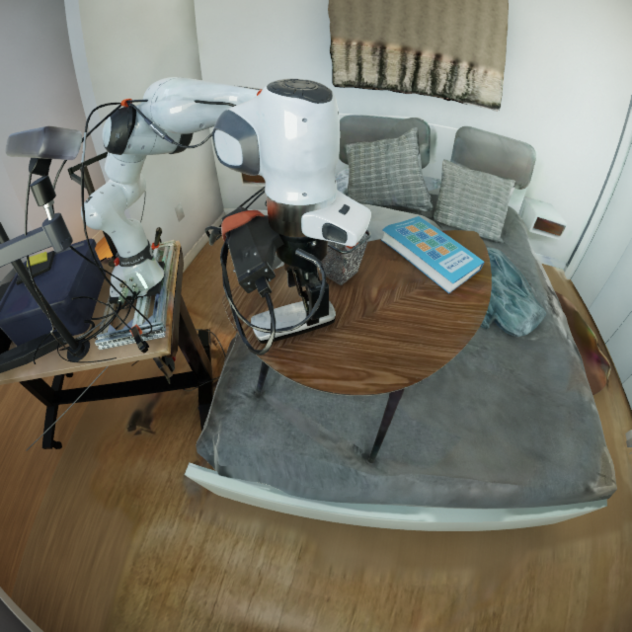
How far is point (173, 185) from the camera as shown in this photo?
1941mm

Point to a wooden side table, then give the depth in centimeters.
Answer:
(407, 340), 59.2 centimeters

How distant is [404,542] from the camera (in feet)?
3.476

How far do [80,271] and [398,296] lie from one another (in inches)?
40.88

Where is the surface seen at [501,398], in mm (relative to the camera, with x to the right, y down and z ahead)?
(687, 306, 987)

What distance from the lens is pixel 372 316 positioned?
0.628m

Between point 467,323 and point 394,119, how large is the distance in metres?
1.661

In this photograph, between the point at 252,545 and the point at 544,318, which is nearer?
the point at 252,545

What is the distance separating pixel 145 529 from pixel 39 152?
1558 mm

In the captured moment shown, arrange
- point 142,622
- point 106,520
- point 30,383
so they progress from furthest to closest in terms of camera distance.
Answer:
point 30,383
point 106,520
point 142,622

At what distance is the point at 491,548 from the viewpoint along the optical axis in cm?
97.8

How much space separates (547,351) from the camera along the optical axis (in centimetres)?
110.6

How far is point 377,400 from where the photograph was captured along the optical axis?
3.294ft

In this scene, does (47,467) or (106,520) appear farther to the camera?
(47,467)

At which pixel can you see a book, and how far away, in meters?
(445, 269), 0.678 meters

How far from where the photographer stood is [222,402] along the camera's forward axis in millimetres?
1061

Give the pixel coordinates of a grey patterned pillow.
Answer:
[386, 177]

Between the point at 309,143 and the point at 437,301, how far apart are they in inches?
19.52

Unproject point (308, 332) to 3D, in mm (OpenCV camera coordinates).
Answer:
(-14, 31, 598)

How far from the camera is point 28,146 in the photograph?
0.171m
